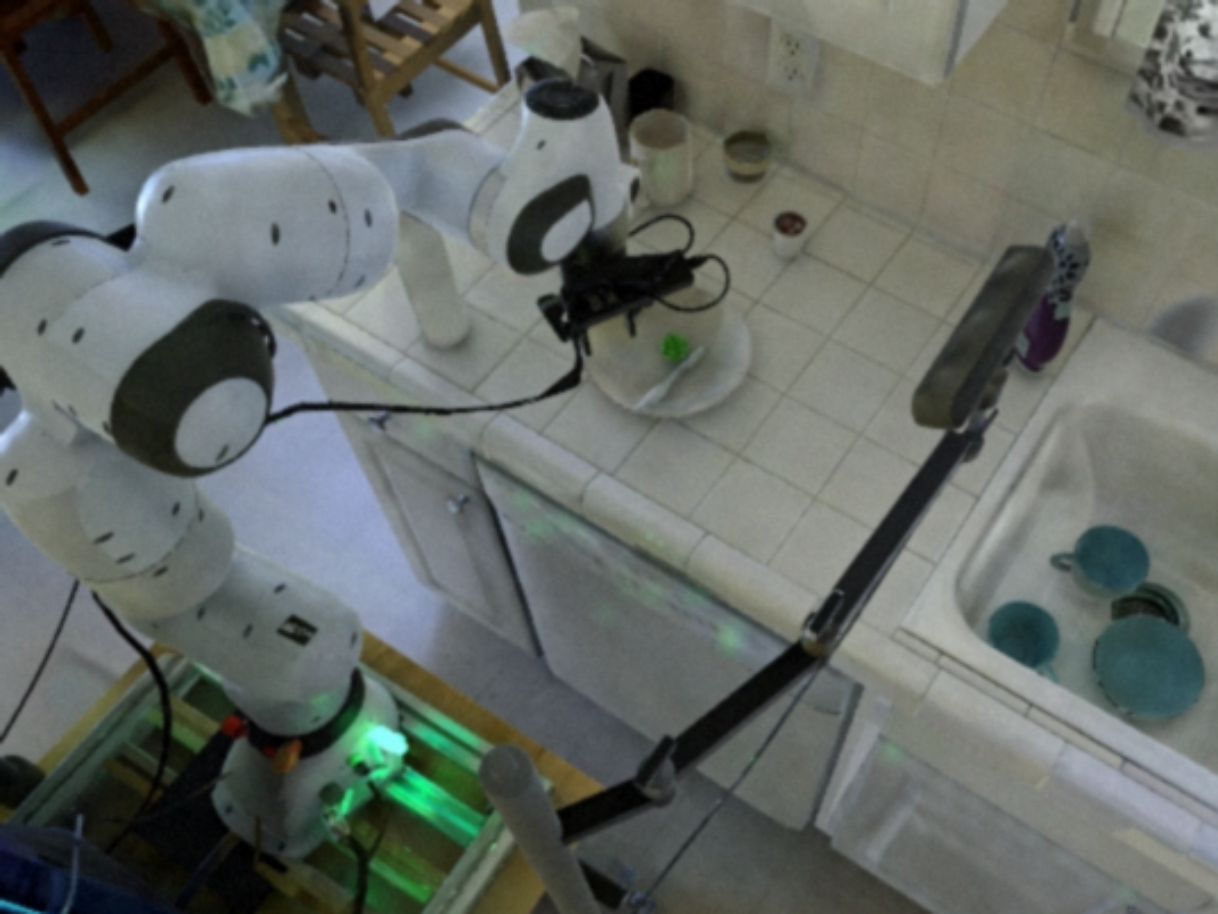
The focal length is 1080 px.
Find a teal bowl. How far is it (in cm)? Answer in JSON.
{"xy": [1155, 681], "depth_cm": 141.8}
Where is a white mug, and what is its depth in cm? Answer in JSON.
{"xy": [661, 178], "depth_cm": 149.7}
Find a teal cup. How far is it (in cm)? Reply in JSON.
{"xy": [1112, 565], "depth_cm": 149.1}
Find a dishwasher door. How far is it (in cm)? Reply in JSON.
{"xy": [584, 599], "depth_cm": 160.7}
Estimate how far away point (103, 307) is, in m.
0.677
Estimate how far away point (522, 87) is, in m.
1.505
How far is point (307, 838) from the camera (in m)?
1.211
